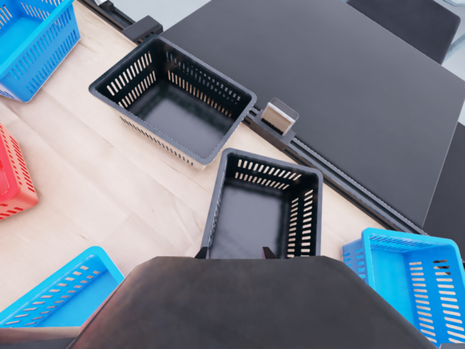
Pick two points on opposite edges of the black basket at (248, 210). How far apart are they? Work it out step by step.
True span ≈ 11.5 cm
Edge pixels: (211, 201), (321, 226)
Span in pixels = √((321 - 211)² + (226 - 201)²) = 113 px
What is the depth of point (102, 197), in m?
0.264
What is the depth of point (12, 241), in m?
0.233
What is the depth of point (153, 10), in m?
1.415
